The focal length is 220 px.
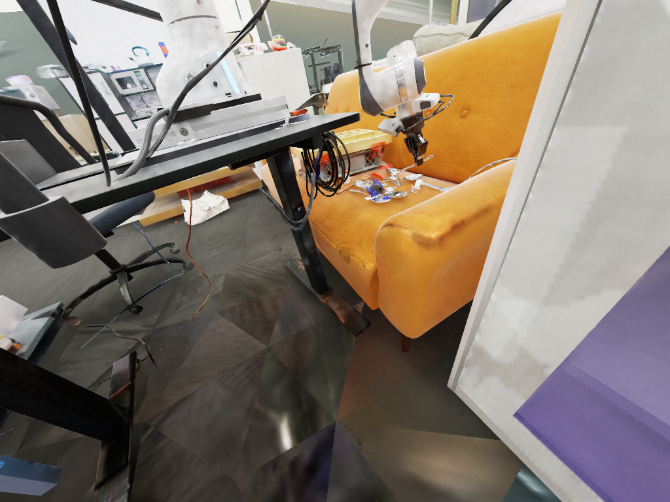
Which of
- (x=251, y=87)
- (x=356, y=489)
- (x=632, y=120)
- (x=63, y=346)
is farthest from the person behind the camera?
(x=251, y=87)

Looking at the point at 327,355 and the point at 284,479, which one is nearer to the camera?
the point at 284,479

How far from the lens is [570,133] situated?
224mm

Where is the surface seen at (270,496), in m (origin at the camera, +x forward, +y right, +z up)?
(0.566, -0.166, -0.634)

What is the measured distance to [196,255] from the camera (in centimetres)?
161.0

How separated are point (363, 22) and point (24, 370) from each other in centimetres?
117.2

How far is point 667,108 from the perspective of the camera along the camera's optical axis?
17.2 cm

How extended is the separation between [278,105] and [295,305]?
0.820m

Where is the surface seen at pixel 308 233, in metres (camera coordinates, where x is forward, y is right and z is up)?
(0.805, -0.097, 0.066)

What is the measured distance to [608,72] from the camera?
18.9cm

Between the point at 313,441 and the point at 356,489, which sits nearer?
the point at 356,489

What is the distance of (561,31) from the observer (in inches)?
7.99

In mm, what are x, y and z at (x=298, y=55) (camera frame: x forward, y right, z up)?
(1668, -276, 1487)

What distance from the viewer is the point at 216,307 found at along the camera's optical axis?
114.8 centimetres

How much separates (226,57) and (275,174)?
28.2 centimetres

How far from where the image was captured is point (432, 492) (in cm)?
52.2

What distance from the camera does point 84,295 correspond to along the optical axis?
4.053 ft

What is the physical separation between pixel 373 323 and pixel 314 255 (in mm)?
372

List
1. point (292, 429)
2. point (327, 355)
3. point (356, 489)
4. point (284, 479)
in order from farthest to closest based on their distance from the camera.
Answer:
point (327, 355)
point (292, 429)
point (284, 479)
point (356, 489)

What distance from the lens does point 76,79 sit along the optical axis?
14.5 centimetres

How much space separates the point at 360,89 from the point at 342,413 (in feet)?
3.173

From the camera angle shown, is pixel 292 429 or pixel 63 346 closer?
pixel 292 429

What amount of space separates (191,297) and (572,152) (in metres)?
1.519
